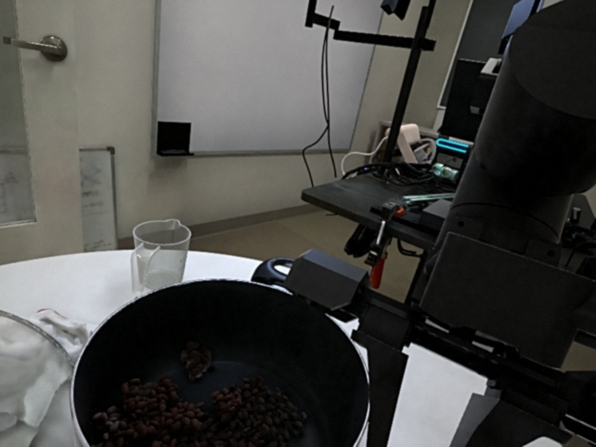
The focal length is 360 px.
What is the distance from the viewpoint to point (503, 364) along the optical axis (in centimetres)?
16.7

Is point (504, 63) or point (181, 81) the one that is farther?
point (181, 81)

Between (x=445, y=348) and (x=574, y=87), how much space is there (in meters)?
0.129

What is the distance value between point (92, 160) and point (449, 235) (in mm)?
1838

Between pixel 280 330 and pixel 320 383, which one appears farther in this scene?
pixel 280 330

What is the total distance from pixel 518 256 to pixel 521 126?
5.1 cm

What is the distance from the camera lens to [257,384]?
0.420 metres

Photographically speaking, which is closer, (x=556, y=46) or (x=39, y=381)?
(x=556, y=46)

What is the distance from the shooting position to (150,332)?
15.46 inches

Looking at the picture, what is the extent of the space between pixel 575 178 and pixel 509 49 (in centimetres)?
5.9

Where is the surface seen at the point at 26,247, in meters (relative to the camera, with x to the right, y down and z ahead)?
(-1.118, 0.102, 1.480)

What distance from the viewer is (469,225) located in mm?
180

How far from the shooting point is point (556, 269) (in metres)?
0.116

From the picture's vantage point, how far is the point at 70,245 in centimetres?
160.6

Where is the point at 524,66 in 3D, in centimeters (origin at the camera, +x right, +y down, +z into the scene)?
(7.9, -5.5, 12.7)

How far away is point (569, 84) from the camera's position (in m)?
0.120

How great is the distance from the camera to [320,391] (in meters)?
0.407
